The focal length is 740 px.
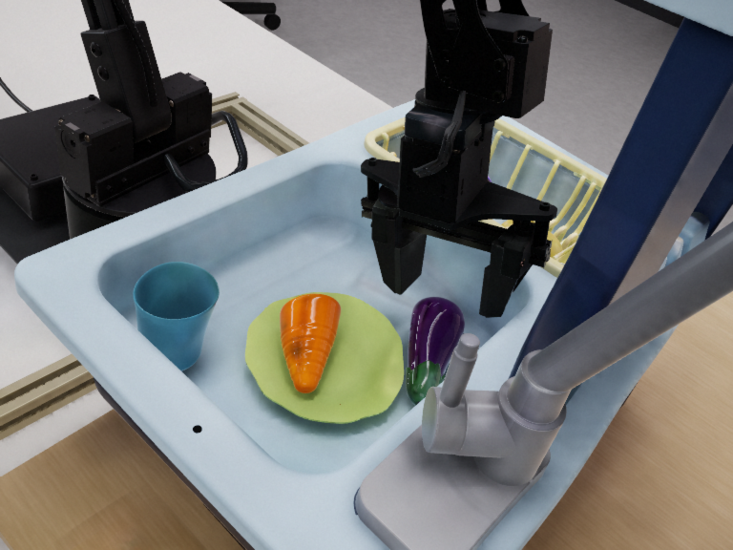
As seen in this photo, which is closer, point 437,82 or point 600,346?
point 600,346

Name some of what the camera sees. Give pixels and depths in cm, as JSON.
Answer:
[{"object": "yellow dish rack", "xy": [557, 266], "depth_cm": 39.3}, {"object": "orange carrot", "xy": [299, 325], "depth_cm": 36.7}]

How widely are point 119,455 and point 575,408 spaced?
260mm

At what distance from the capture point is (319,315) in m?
0.370

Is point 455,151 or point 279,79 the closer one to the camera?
point 455,151

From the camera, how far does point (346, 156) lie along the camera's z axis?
17.72 inches

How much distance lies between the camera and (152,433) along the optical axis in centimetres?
28.5

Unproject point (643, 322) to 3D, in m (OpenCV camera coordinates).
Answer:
(0.083, 0.014, 0.222)

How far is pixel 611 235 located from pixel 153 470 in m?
0.296

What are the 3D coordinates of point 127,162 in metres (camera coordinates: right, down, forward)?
(-0.150, -0.070, 0.463)

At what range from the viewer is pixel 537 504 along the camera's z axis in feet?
0.935

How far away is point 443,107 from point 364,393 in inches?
5.79

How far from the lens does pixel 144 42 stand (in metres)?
0.450

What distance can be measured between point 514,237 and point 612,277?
88 mm

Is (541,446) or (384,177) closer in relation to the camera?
(541,446)

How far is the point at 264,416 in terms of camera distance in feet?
1.168

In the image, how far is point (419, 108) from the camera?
31.8 cm

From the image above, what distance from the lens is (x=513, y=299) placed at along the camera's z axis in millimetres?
402
